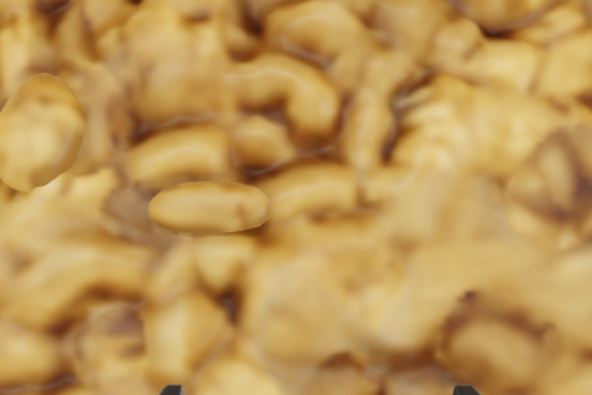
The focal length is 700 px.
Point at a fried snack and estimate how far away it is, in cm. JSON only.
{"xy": [174, 210], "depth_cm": 20.0}
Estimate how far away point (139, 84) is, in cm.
20.9
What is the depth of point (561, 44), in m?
0.21
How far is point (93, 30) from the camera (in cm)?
21.6
